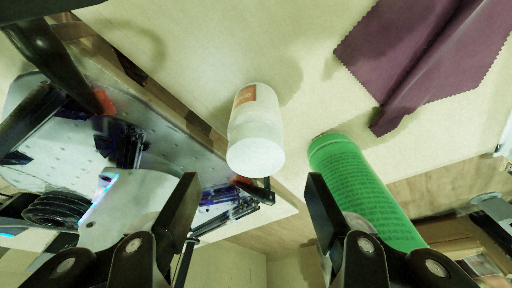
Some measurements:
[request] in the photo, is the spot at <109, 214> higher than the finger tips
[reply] No.
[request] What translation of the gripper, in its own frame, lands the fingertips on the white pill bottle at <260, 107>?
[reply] Right: 0.006m / up: 0.035m / forward: 0.041m.
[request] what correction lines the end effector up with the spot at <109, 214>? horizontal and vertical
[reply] Left: 0.197m / down: 0.117m.
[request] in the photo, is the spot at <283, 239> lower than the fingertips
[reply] Yes.
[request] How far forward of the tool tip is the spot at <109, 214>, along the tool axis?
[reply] 0.053m.
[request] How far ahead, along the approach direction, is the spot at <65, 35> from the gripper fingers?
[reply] 0.125m.
